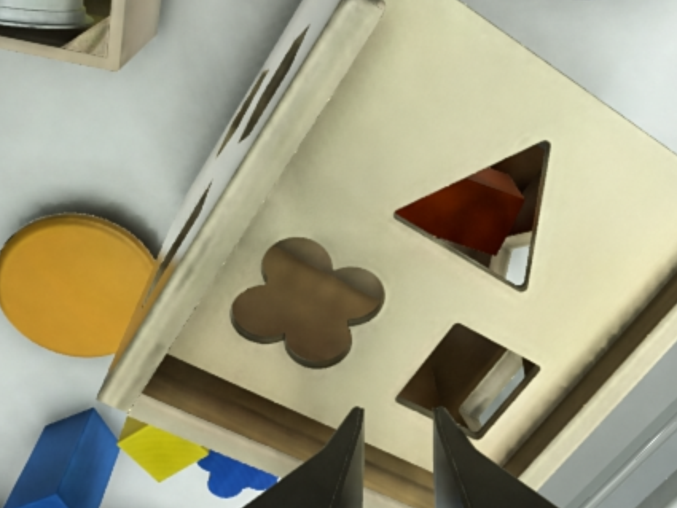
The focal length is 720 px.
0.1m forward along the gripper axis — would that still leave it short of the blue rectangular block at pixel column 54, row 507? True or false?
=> true
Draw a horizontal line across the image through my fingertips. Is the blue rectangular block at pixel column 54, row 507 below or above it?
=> below
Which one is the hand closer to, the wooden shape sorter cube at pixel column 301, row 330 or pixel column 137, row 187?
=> the wooden shape sorter cube at pixel column 301, row 330
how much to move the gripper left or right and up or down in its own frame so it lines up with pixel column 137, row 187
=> 0.120m to the left and 0.057m up
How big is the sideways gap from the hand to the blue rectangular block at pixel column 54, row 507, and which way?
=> 0.156m to the left
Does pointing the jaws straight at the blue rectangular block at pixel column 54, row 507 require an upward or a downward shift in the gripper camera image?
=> down
